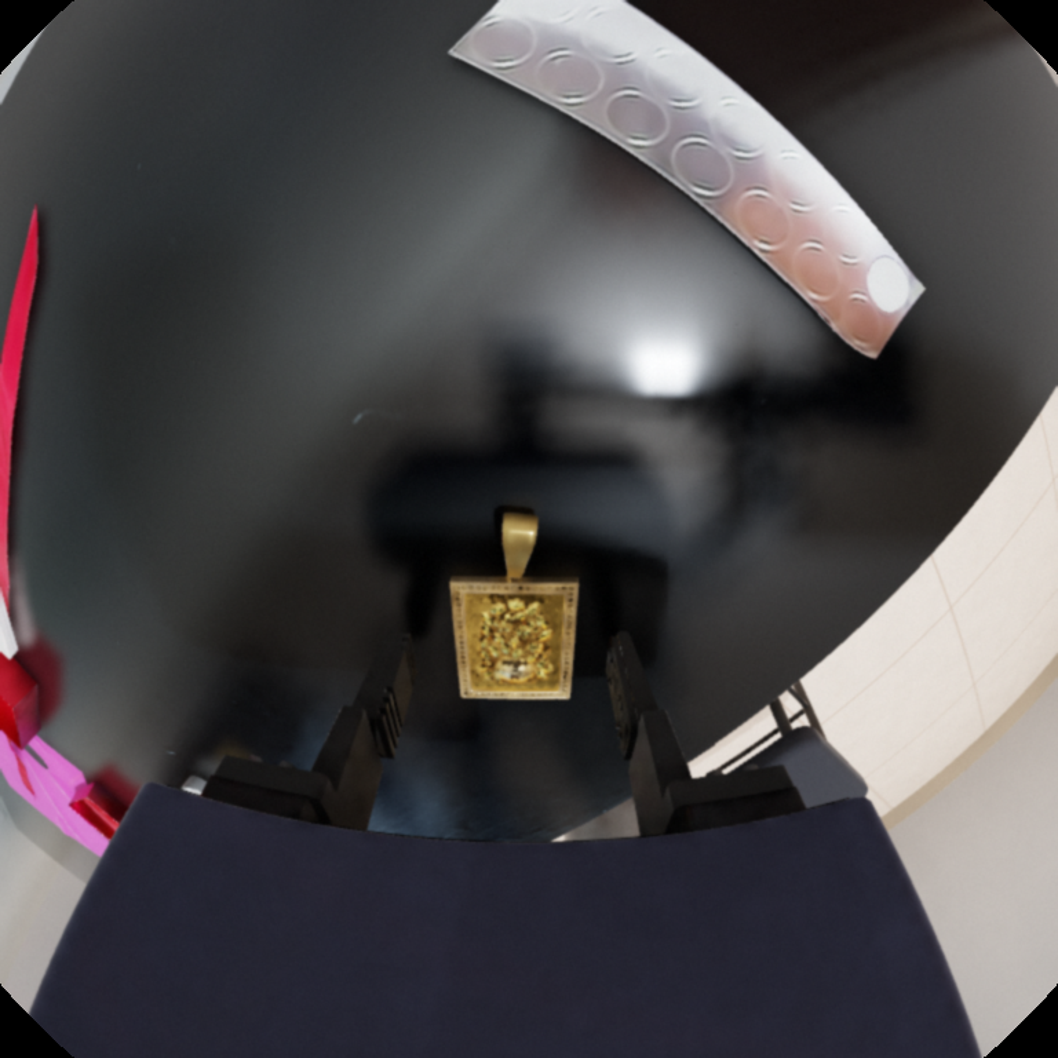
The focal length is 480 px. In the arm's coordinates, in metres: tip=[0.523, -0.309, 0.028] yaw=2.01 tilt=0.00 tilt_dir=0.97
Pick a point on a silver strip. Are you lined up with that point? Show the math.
Silver strip: pixel (839, 273)
Where the gripper would land: (508, 645)
Offset right in the image: about 0.093 m
Offset up in the image: about 0.119 m
Image right, in the arm's axes = (cos(yaw), sin(yaw)) = (cos(2.01), sin(2.01)) = (-0.425, 0.905)
Image up, in the arm's axes = (-sin(yaw), cos(yaw)) = (-0.905, -0.425)
Move = offset right * image right + offset up * image up = 0.093 * (-0.425, 0.905) + 0.119 * (-0.905, -0.425) = (-0.147, 0.034) m
New position = tip + move = (0.523, -0.309) + (-0.147, 0.034) = (0.376, -0.275) m
Distance to move = sqrt((-0.147)^2 + 0.034^2) = 0.151 m
Lined up (within 0.02 m)? 0.151 >= 0.02, so no
